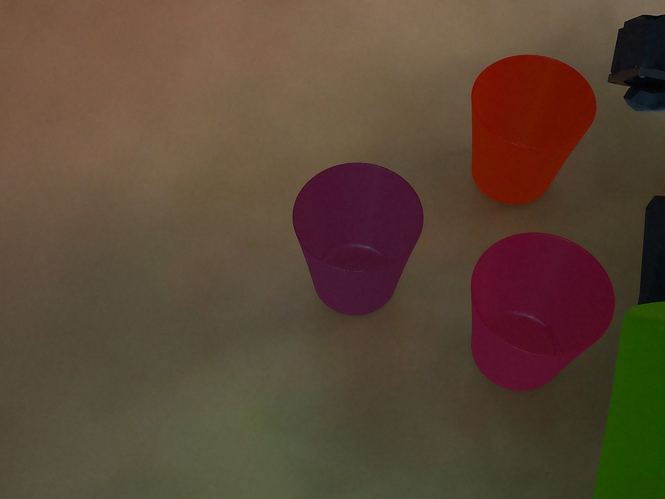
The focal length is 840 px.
The real-world width of the pink cup @ (556, 289) is close to 79mm.
From the image, the width of the purple cup @ (353, 273) is estimated at 78mm.
